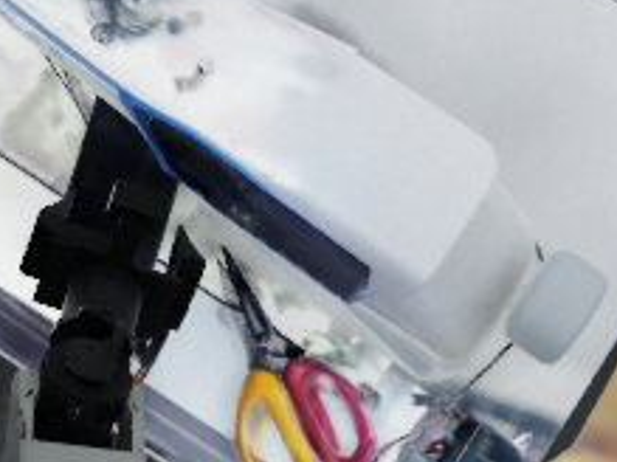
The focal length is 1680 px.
estimated depth of the handwheel @ 564,294 = 118.9 centimetres
more remote of the white sewing machine @ 302,215 and the scissors @ 266,370 = The scissors
the point at 254,226 depth estimate = 121.3 centimetres
range to the point at 105,356 = 118.2 centimetres
